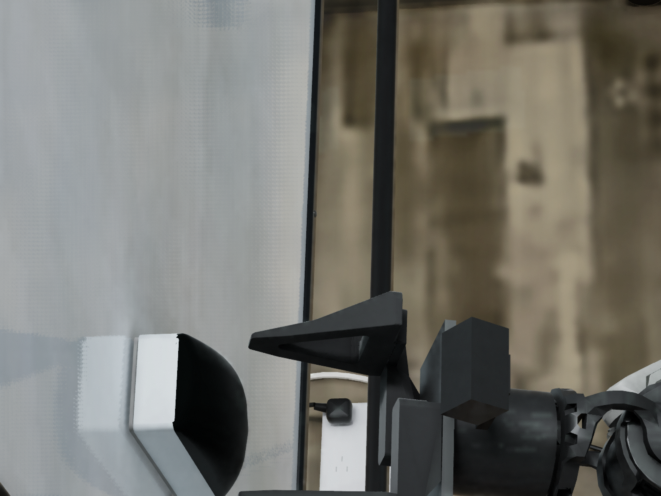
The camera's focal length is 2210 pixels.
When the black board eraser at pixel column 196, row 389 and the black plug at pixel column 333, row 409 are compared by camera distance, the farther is the black plug.
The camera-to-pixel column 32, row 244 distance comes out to 0.9 m.
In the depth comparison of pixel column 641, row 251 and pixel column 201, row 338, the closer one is pixel column 201, row 338.
